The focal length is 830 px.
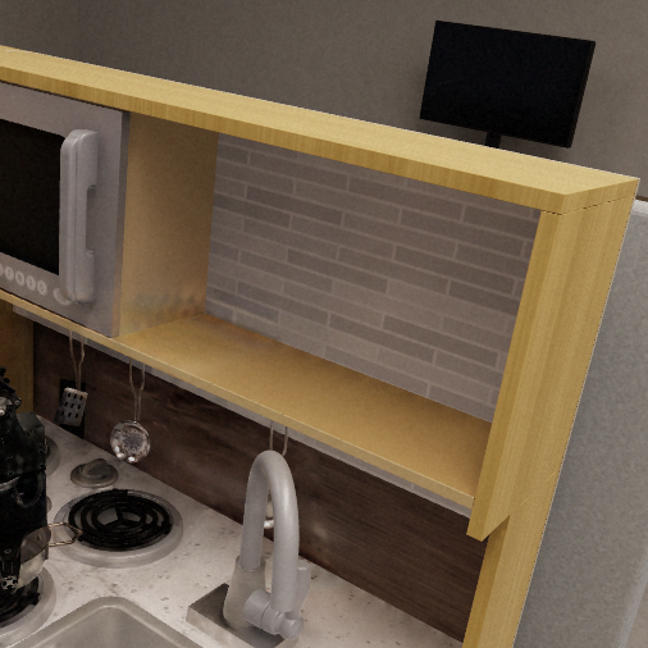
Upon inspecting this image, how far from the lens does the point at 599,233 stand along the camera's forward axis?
565mm

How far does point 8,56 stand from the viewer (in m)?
0.852

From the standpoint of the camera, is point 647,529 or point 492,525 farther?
point 647,529

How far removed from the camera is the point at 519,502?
608 mm

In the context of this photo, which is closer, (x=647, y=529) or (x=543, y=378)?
(x=543, y=378)

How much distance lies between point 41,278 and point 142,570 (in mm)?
301

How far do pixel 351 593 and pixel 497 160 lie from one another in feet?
1.512

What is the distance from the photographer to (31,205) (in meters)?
0.779

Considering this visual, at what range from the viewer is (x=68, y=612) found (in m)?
0.745

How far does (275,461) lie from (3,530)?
8.64 inches

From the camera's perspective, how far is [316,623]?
0.775m

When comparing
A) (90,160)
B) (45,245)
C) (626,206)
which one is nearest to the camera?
(626,206)

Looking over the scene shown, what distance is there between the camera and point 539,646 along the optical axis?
823 millimetres

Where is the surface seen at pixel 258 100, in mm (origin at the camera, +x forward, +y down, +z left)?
(778, -205, 61)

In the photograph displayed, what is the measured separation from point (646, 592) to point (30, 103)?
1775 mm

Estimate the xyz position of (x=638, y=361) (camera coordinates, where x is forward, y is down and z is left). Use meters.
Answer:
(0.713, 0.033, -0.272)

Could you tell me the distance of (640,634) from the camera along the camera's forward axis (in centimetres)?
177.7

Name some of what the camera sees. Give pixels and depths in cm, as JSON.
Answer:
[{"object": "hanging metal spatula", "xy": [63, 400], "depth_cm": 96.1}, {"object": "microwave door", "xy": [44, 222], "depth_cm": 77.3}, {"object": "shiny perforated disc", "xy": [140, 429], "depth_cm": 91.3}, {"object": "tap spout", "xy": [273, 466], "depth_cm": 62.9}]
